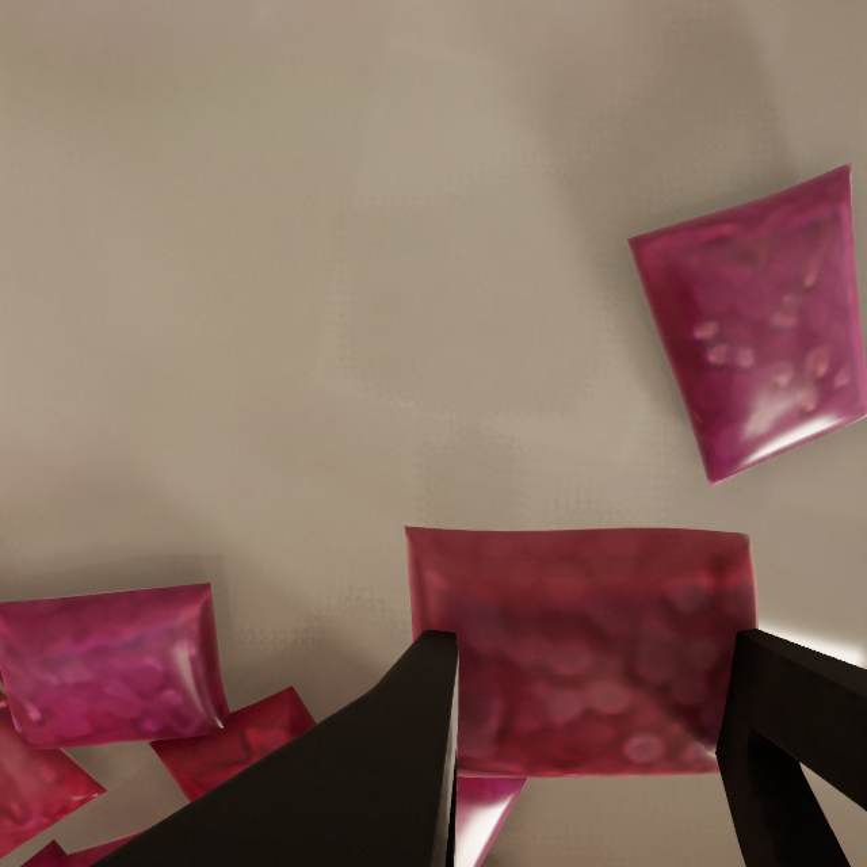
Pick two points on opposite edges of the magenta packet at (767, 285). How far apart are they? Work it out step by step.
True size ~ 4.7 cm
Endpoints: (739, 204), (819, 437)
Size in the image = sqrt((819 - 739)**2 + (437 - 204)**2) = 246 px
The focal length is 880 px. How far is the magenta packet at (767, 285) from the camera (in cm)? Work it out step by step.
Distance = focal length * true size / size in the image = 880 * 4.7 / 246 = 16.8 cm
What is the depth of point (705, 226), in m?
0.155
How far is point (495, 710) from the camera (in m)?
0.106
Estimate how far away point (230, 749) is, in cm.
19.1
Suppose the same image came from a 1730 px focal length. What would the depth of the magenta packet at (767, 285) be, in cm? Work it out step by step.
Distance = focal length * true size / size in the image = 1730 * 4.7 / 246 = 33.1 cm
